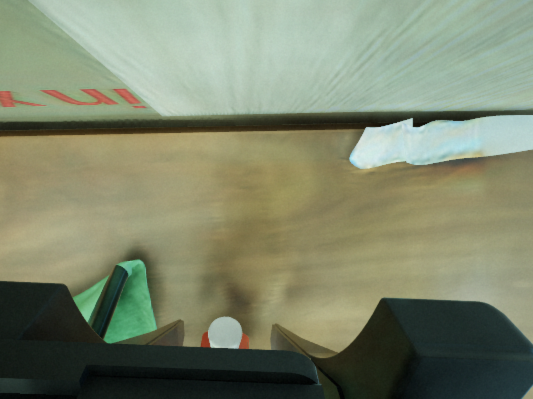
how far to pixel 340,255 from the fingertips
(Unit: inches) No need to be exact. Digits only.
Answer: 3
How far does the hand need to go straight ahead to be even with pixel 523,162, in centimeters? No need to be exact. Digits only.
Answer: 4
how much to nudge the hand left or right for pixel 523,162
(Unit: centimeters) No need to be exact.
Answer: right: 15
